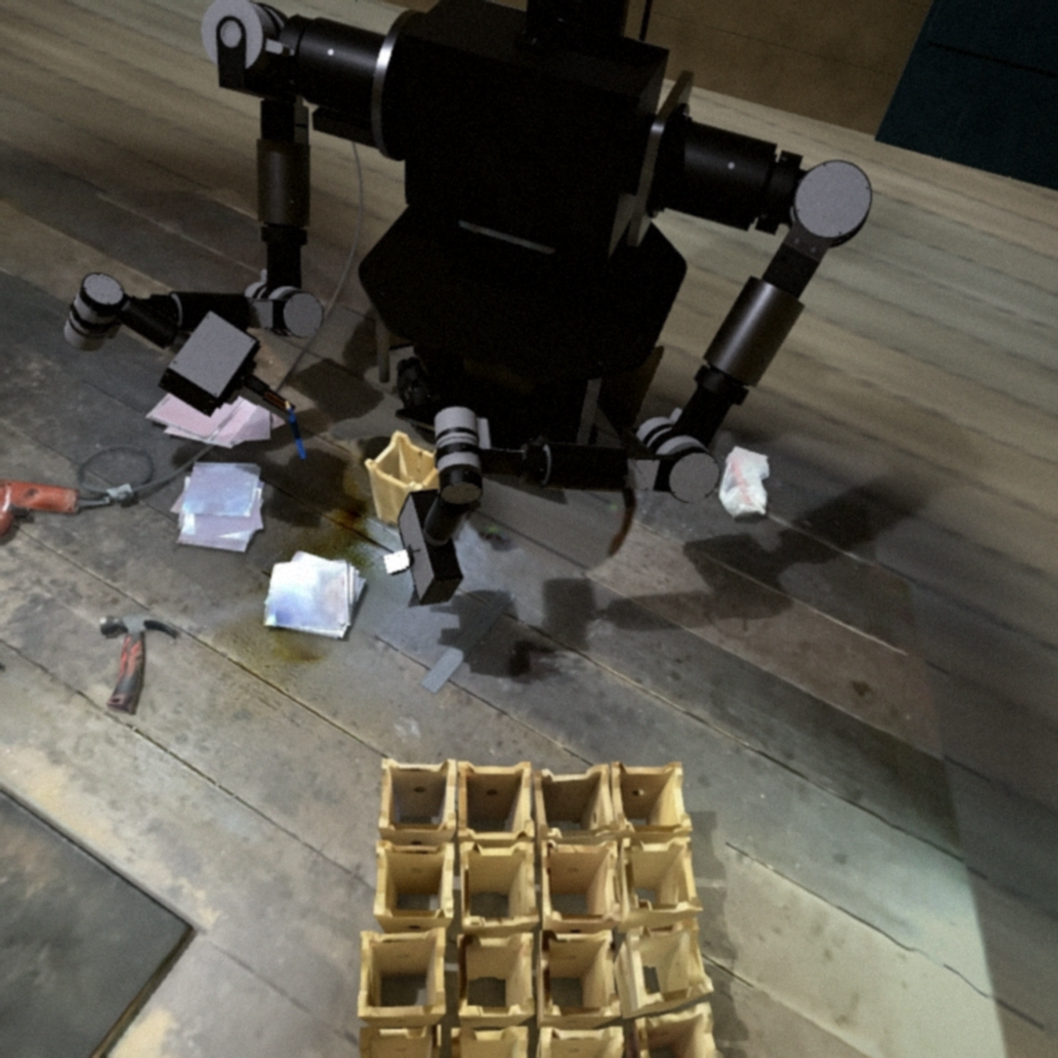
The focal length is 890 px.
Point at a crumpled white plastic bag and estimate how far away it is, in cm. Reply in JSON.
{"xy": [740, 470], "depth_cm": 176.0}
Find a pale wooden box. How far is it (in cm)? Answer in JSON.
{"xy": [671, 956], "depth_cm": 114.1}
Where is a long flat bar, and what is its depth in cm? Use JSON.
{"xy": [438, 670], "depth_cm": 143.1}
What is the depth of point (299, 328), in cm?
151.0
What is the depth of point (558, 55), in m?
1.191
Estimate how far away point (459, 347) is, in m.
1.423
